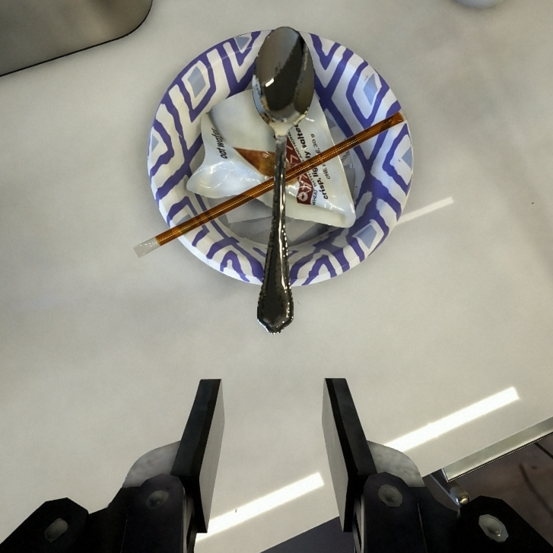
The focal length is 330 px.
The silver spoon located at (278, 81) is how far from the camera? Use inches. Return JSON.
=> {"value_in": 7.7}
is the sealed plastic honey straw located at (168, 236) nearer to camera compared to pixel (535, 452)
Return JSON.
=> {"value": true}
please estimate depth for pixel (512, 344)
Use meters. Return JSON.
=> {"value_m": 0.219}
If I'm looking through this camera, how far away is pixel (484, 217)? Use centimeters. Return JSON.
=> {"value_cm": 22.6}
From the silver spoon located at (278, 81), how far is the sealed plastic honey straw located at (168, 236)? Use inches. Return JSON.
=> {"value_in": 4.4}
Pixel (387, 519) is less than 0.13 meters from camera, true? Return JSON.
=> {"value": true}
